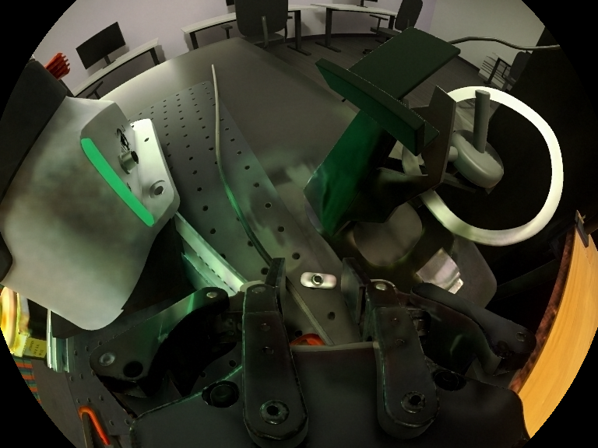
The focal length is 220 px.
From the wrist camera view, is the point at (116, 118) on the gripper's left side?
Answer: yep
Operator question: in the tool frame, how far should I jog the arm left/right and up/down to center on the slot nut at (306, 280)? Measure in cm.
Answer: It's 0.4 centimetres left and 1.3 centimetres down in the gripper's frame.
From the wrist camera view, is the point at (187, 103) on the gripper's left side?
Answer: yep
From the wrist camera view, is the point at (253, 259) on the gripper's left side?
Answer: yep
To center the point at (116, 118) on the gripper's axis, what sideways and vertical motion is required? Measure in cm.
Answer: The alignment correction needed for the point at (116, 118) in the gripper's frame is 16.6 centimetres left and 11.8 centimetres up.
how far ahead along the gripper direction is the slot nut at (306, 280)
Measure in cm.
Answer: Still 1.5 centimetres.
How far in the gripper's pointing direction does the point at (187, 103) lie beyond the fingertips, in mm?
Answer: 187 millimetres along the approach axis.
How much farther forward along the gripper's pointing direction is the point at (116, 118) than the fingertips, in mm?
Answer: Around 20 millimetres to go.
